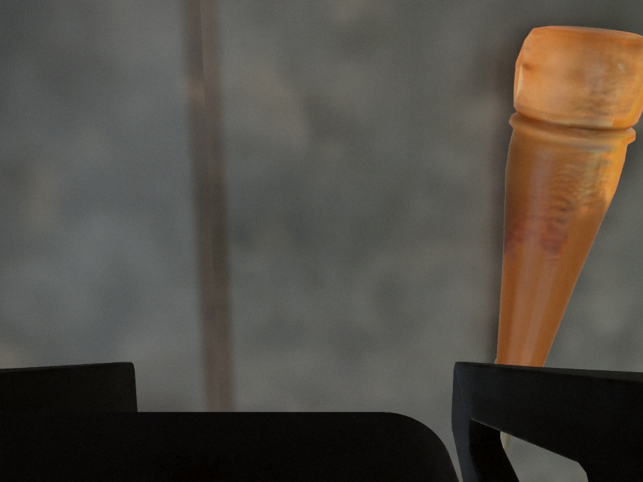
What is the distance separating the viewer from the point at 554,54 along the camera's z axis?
0.571ft

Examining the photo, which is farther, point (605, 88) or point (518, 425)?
point (605, 88)

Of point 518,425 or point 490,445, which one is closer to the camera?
point 518,425

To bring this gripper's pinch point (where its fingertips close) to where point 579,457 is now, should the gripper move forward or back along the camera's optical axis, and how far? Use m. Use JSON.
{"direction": "back", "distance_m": 0.059}

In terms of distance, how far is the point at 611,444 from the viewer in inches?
2.58

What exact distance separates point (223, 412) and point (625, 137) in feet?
0.538

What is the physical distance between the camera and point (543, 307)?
0.672 ft

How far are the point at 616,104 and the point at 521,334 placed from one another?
0.258 ft

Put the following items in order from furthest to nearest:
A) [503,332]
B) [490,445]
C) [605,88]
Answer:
[503,332] > [605,88] > [490,445]

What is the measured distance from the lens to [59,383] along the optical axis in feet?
0.312

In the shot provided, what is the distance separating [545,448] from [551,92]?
0.120 meters

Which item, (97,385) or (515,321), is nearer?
(97,385)

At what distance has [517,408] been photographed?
0.092 metres

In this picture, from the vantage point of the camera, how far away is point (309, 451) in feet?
0.154

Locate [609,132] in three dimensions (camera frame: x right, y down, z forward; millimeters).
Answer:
(80, -30, 179)

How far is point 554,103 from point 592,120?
0.011 metres

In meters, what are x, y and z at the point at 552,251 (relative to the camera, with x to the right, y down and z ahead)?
(0.070, 0.003, 0.195)

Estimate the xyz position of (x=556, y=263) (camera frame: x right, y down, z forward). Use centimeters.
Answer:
(7.2, 0.7, 19.6)

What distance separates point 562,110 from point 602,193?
0.093 ft

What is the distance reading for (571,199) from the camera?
18.6 cm

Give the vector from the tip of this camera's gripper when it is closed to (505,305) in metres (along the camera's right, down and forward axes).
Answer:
(0.066, -0.010, 0.082)

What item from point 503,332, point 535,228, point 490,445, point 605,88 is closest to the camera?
point 490,445

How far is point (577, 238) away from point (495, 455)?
0.098 meters

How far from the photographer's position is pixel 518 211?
0.643 feet

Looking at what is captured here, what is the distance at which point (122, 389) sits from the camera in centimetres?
12.2

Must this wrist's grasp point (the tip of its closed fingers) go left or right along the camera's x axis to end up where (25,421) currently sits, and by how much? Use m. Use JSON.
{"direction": "left", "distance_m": 0.018}

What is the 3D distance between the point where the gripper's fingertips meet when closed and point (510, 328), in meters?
0.106
